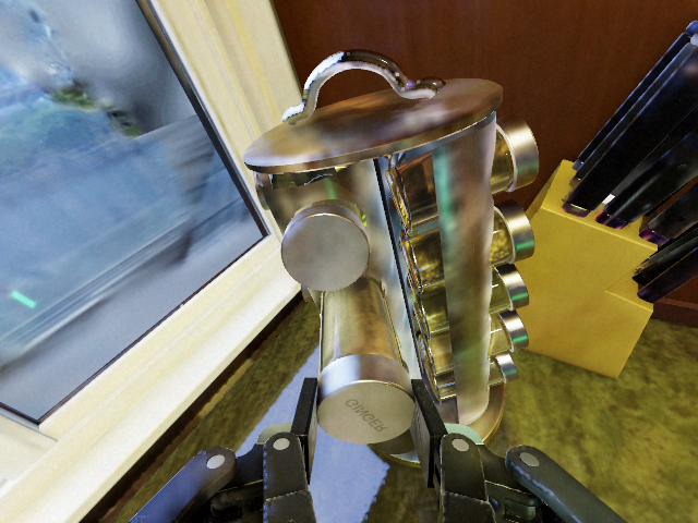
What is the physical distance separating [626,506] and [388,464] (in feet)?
0.69

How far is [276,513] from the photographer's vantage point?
0.07m

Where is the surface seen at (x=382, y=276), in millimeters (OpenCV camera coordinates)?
(22, 10, 204)

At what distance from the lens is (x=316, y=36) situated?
402 mm

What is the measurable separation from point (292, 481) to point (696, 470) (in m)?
0.39

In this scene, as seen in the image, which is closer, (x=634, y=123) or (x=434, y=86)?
(x=434, y=86)

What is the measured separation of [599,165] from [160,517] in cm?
30.7

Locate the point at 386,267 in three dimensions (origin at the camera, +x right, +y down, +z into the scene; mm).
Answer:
(26, 4, 206)

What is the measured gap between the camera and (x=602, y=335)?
1.007 ft

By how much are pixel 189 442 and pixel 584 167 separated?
564 mm

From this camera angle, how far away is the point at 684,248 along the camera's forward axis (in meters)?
0.24

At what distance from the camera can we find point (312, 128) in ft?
0.68

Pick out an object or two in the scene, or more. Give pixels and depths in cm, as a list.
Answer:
- knife (644, 124): 19.7 cm

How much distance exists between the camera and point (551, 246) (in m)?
0.28

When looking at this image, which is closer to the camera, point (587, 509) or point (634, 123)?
point (587, 509)

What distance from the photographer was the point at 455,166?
0.491 ft

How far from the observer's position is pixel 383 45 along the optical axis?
0.36m

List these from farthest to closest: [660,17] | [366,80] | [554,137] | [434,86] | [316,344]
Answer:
[316,344] > [366,80] > [554,137] > [660,17] > [434,86]
